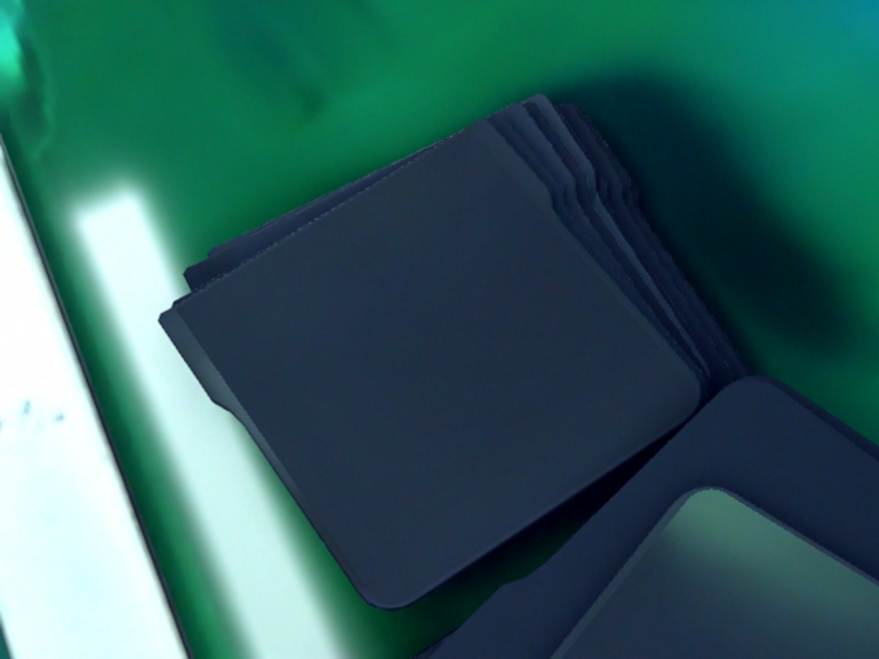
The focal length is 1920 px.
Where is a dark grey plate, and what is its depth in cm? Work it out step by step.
Location: (400, 327)
Edge pixels: (273, 468), (591, 256)
Apparent size = sqrt((591 - 273)^2 + (468 - 256)^2) = 382 px
Physical size ≈ 12.7 cm
Depth = focal length * physical size / apparent size = 1920 * 12.7 / 382 = 63.8 cm
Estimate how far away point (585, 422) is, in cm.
60.8
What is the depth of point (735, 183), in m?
0.691
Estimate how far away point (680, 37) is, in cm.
73.1
